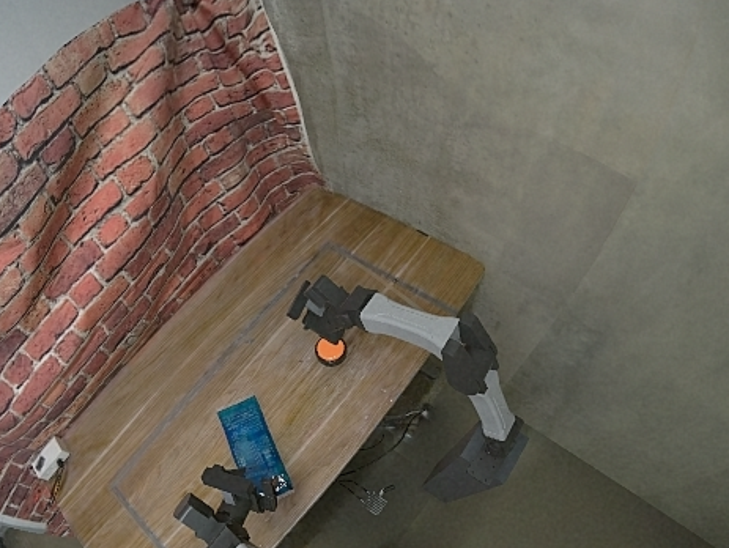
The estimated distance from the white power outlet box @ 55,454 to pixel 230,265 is 0.868 metres.
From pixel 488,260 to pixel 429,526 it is 1.196 metres.
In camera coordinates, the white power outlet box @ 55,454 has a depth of 0.798 metres.
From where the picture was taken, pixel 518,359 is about 1.438 metres away.
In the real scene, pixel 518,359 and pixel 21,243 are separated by 1.644 metres, point to point.
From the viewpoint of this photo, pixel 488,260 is 1.204 metres away.
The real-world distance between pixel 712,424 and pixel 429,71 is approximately 1.441 metres.
